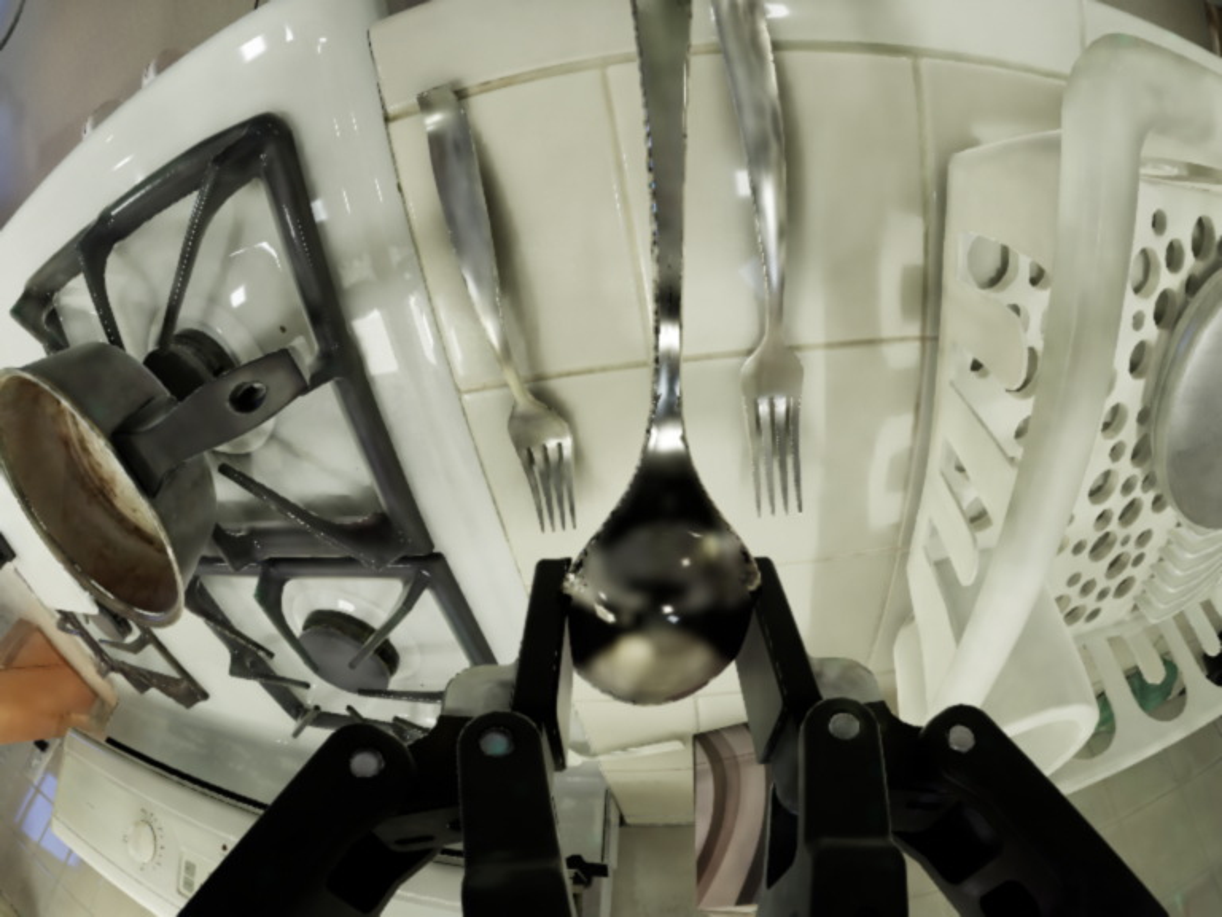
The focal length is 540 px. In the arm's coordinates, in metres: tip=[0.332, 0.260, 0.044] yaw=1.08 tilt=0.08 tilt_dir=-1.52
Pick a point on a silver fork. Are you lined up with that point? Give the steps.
Silver fork: at (465, 185)
Going straight down, the gripper lands at: (654, 378)
Gap right in the picture ~ -0.066 m
Gap up in the picture ~ 0.076 m
Picture right, in the arm's axes = (cos(yaw), sin(yaw)) = (cos(1.08), sin(1.08)) = (0.471, 0.882)
Picture up, in the arm's axes = (-sin(yaw), cos(yaw)) = (-0.882, 0.471)
Move = gap right * picture right + gap up * picture up = -0.066 * (0.471, 0.882) + 0.076 * (-0.882, 0.471) = (-0.098, -0.022) m
Target = tip + move = (0.332, 0.260) + (-0.098, -0.022) = (0.234, 0.238) m
Length of the move = sqrt((-0.098)**2 + (-0.022)**2) = 0.100 m
Lined up (within 0.02 m)? 0.100 >= 0.02, so no
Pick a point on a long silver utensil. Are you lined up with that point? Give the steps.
Long silver utensil: at (742, 31)
Going straight down, the gripper lands at: (654, 378)
Gap right in the picture ~ 0.026 m
Gap up in the picture ~ 0.130 m
Picture right, in the arm's axes = (cos(yaw), sin(yaw)) = (cos(1.08), sin(1.08)) = (0.471, 0.882)
Picture up, in the arm's axes = (-sin(yaw), cos(yaw)) = (-0.882, 0.471)
Move = gap right * picture right + gap up * picture up = 0.026 * (0.471, 0.882) + 0.130 * (-0.882, 0.471) = (-0.102, 0.084) m
Target = tip + move = (0.332, 0.260) + (-0.102, 0.084) = (0.230, 0.344) m
Length of the move = sqrt((-0.102)**2 + 0.084**2) = 0.132 m
Lined up (within 0.02 m)? 0.132 >= 0.02, so no
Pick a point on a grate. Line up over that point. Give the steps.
Grate: at (269, 597)
Going straight down, the gripper lands at: (654, 378)
Gap right in the picture ~ -0.232 m
Gap up in the picture ~ -0.142 m
Picture right, in the arm's axes = (cos(yaw), sin(yaw)) = (cos(1.08), sin(1.08)) = (0.471, 0.882)
Picture up, in the arm's axes = (-sin(yaw), cos(yaw)) = (-0.882, 0.471)
Move = gap right * picture right + gap up * picture up = -0.232 * (0.471, 0.882) + (-0.142) * (-0.882, 0.471) = (0.016, -0.272) m
Target = tip + move = (0.332, 0.260) + (0.016, -0.272) = (0.348, -0.012) m
Length of the move = sqrt(0.016**2 + (-0.272)**2) = 0.272 m
Lined up to begin with (within 0.02 m)? 0.272 >= 0.02, so no
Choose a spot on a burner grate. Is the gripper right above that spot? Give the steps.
Burner grate: at (284, 179)
Going straight down, the gripper lands at: (654, 378)
Gap right in the picture ~ -0.145 m
Gap up in the picture ~ 0.088 m
Picture right, in the arm's axes = (cos(yaw), sin(yaw)) = (cos(1.08), sin(1.08)) = (0.471, 0.882)
Picture up, in the arm's axes = (-sin(yaw), cos(yaw)) = (-0.882, 0.471)
Move = gap right * picture right + gap up * picture up = -0.145 * (0.471, 0.882) + 0.088 * (-0.882, 0.471) = (-0.146, -0.086) m
Target = tip + move = (0.332, 0.260) + (-0.146, -0.086) = (0.186, 0.174) m
Length of the move = sqrt((-0.146)**2 + (-0.086)**2) = 0.169 m
Lined up (within 0.02 m)? 0.169 >= 0.02, so no
